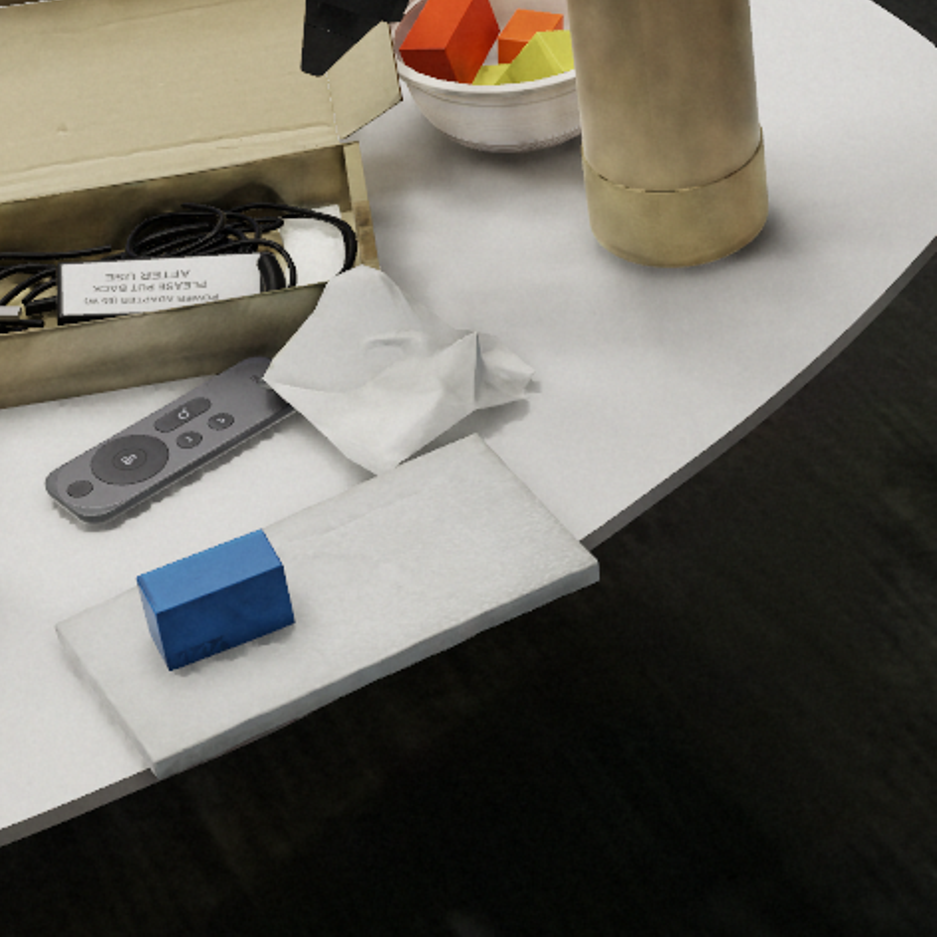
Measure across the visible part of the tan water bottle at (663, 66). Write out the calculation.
Actual size: about 8.9 cm
Endpoints: (576, 75), (754, 57)
Apparent size = sqrt((754 - 576)^2 + (75 - 57)^2) = 179 px
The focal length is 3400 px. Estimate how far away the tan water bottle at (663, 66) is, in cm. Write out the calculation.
Distance from the camera = focal length * actual size / apparent size = 3400 * 8.9 / 179 = 169.1 cm
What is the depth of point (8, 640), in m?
1.587
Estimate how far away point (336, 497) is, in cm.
161.4
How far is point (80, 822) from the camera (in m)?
2.599
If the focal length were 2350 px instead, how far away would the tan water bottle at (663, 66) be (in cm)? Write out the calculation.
Distance from the camera = focal length * actual size / apparent size = 2350 * 8.9 / 179 = 116.8 cm
